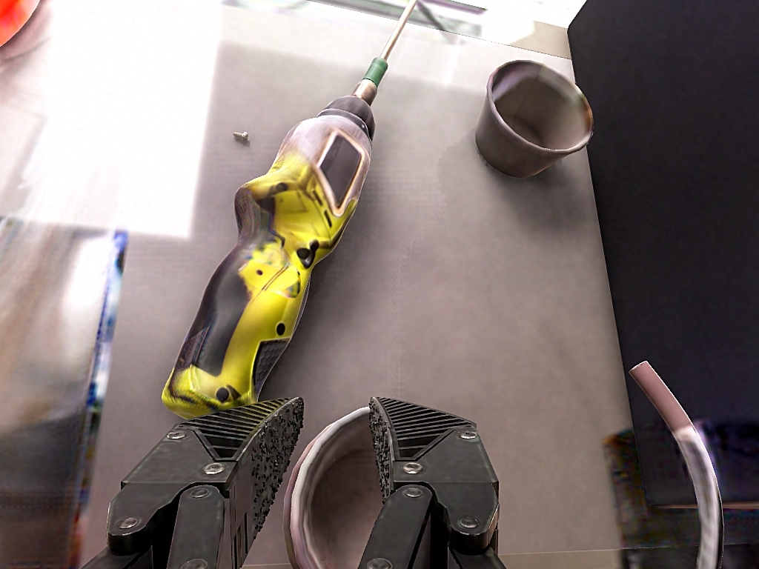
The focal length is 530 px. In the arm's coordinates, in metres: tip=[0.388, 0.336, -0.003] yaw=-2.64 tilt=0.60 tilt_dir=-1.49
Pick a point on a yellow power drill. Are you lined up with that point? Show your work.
Yellow power drill: at (274, 230)
Where the gripper would land if lowered straight down: (301, 447)
Error right in the image ≈ -0.027 m
Error up in the image ≈ 0.100 m
Image right, in the arm's axes = (cos(yaw), sin(yaw)) = (cos(-2.64), sin(-2.64)) = (-0.877, -0.481)
Image up, in the arm's axes = (-sin(yaw), cos(yaw)) = (0.481, -0.877)
Move = error right × image right + error up × image up = -0.027 × (-0.877, -0.481) + 0.100 × (0.481, -0.877) = (0.072, -0.075) m
Target = tip + move = (0.388, 0.336) + (0.072, -0.075) = (0.460, 0.261) m
Distance to move = √(0.072² + (-0.075)²) = 0.104 m
Lined up (within 0.02 m)? 0.104 ≥ 0.02, so no
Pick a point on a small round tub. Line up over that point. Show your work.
Small round tub: at (515, 105)
Where the gripper would land if lowered straight down: (301, 447)
Error right in the image ≈ 0.150 m
Error up in the image ≈ 0.259 m
Image right, in the arm's axes = (cos(yaw), sin(yaw)) = (cos(-2.64), sin(-2.64)) = (-0.877, -0.481)
Image up, in the arm's axes = (-sin(yaw), cos(yaw)) = (0.481, -0.877)
Move = error right × image right + error up × image up = 0.150 × (-0.877, -0.481) + 0.259 × (0.481, -0.877) = (-0.007, -0.299) m
Target = tip + move = (0.388, 0.336) + (-0.007, -0.299) = (0.381, 0.037) m
Distance to move = √((-0.007)² + (-0.299)²) = 0.299 m
Lined up to begin with (within 0.02 m)? 0.299 ≥ 0.02, so no
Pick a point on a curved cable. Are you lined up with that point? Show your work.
Curved cable: at (707, 556)
Where the gripper would land if lowered straight down: (301, 447)
Error right in the image ≈ 0.190 m
Error up in the image ≈ -0.053 m
Image right, in the arm's axes = (cos(yaw), sin(yaw)) = (cos(-2.64), sin(-2.64)) = (-0.877, -0.481)
Image up, in the arm's axes = (-sin(yaw), cos(yaw)) = (0.481, -0.877)
Move = error right × image right + error up × image up = 0.190 × (-0.877, -0.481) + (-0.053) × (0.481, -0.877) = (-0.192, -0.045) m
Target = tip + move = (0.388, 0.336) + (-0.192, -0.045) = (0.196, 0.291) m
Distance to move = √((-0.192)² + (-0.045)²) = 0.197 m
Lined up (within 0.02 m)? 0.197 ≥ 0.02, so no
